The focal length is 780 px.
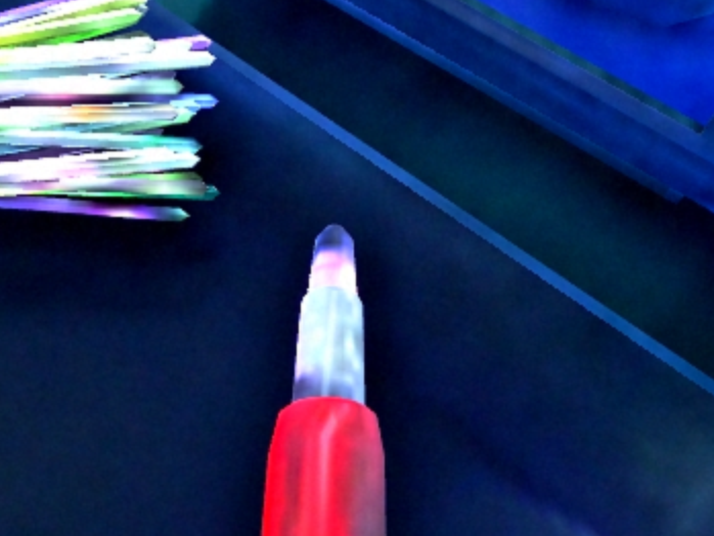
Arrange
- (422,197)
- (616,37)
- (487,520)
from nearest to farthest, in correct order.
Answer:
(487,520)
(422,197)
(616,37)

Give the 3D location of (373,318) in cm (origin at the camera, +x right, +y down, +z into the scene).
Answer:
(0.3, 0.8, 11.9)

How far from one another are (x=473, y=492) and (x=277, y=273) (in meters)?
0.045

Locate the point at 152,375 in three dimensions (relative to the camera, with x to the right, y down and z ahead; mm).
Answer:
(-30, 16, 116)

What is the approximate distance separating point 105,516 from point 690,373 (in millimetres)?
87

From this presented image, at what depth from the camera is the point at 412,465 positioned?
10.9cm

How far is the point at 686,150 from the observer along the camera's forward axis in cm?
11.4

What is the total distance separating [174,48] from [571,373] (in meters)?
0.077

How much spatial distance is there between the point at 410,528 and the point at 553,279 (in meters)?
0.045

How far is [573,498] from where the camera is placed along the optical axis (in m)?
0.107

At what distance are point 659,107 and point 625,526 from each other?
0.062 meters

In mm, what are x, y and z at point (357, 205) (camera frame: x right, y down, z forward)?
(0, -10, 128)

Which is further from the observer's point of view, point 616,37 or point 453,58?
point 616,37

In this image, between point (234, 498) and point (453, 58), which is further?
point (453, 58)

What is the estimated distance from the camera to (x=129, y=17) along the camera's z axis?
4.89 inches

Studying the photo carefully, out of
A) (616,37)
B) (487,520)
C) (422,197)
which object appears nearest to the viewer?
(487,520)

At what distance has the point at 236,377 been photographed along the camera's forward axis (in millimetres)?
115

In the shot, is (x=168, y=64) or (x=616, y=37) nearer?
(x=168, y=64)

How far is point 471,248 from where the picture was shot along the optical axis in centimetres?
12.4

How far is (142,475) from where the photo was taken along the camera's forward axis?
10.9 cm

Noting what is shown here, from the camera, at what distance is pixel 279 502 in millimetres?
94

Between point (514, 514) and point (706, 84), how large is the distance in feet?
0.340

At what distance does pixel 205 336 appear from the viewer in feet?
0.388
